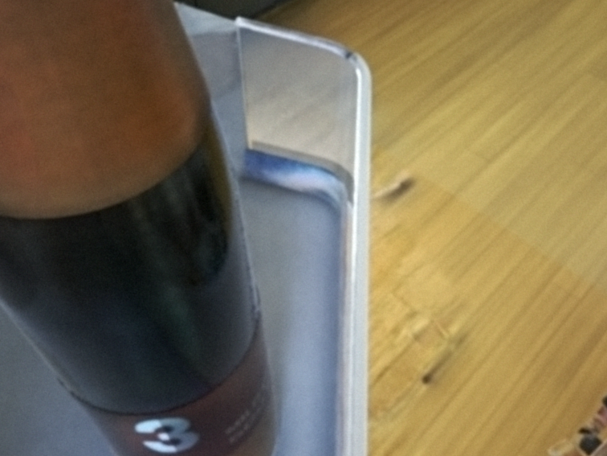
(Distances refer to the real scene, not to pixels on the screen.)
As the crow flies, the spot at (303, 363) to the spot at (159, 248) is 17 centimetres.
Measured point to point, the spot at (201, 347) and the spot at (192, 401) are 2 centimetres apart.
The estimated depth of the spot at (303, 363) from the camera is 28 centimetres.
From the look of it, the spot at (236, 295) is 15 centimetres from the camera.
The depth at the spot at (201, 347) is 15 centimetres.
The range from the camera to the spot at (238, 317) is 16 centimetres.
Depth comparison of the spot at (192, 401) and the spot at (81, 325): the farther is the spot at (192, 401).
